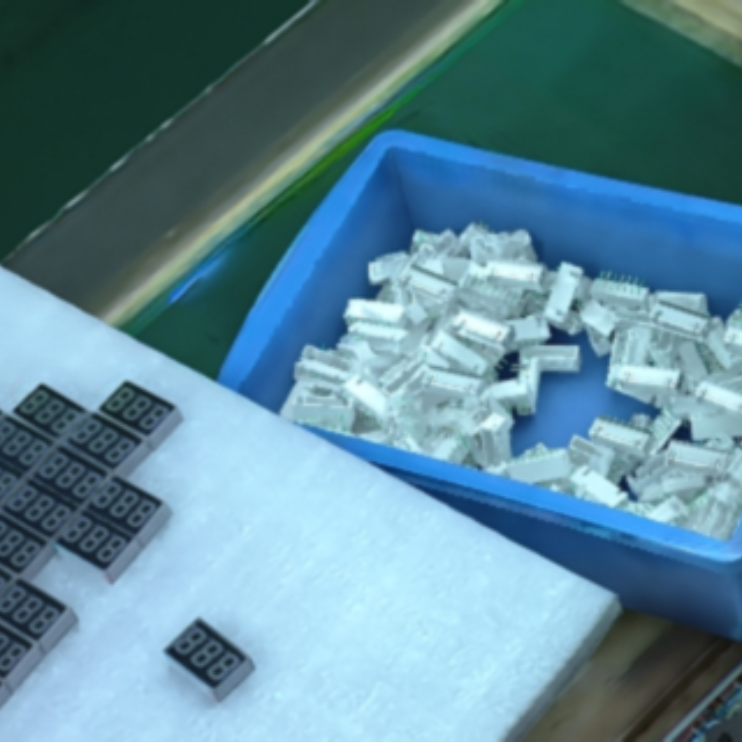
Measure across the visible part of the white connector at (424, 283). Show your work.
Real size ≈ 2.1 cm
Endpoints: (403, 275), (459, 296)
Size in pixels = √((459 - 403)² + (296 - 275)²) = 60 px
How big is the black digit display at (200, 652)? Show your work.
Real size ≈ 2.4 cm
Endpoints: (178, 635), (239, 683)
Size in pixels = √((239 - 178)² + (683 - 635)²) = 78 px
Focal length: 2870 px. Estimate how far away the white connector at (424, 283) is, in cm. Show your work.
Depth = focal length × real size / size in pixels = 2870 × 2.1 / 60 = 100.5 cm
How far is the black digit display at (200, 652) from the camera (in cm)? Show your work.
Depth = focal length × real size / size in pixels = 2870 × 2.4 / 78 = 88.3 cm
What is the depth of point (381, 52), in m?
1.09
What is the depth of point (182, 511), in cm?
88.6
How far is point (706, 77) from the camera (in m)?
1.06
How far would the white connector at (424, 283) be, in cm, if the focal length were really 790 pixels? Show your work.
Depth = focal length × real size / size in pixels = 790 × 2.1 / 60 = 27.6 cm
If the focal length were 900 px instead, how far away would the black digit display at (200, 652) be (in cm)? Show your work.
Depth = focal length × real size / size in pixels = 900 × 2.4 / 78 = 27.7 cm
